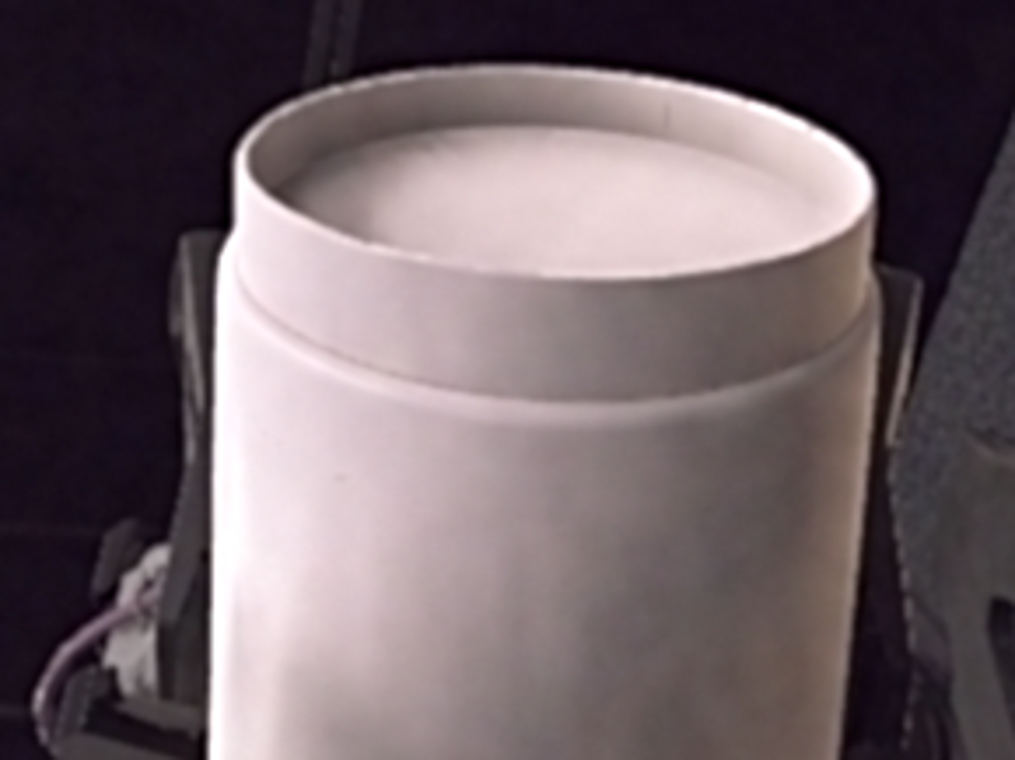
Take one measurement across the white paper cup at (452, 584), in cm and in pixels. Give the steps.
Real size ≈ 6.0 cm
Edge pixels: (214, 574), (853, 601)
Size in pixels = √((853 − 214)² + (601 − 574)²) = 640 px
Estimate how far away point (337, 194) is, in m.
0.10
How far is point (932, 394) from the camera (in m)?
1.83
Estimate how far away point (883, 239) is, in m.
1.76
